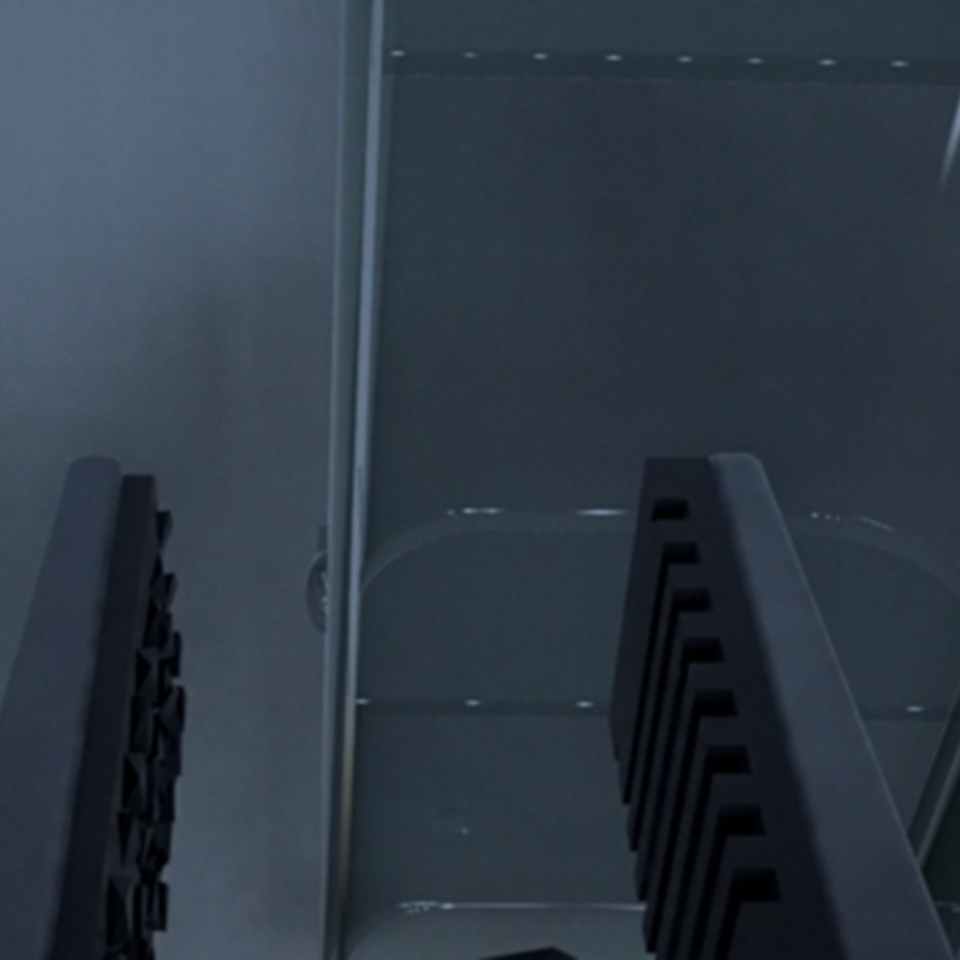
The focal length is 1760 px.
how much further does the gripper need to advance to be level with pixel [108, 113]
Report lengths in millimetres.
~41 millimetres
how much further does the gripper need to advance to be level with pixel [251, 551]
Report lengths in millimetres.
~41 millimetres
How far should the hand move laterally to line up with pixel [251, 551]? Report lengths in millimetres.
Left 13 millimetres
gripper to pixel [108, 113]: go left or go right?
Left
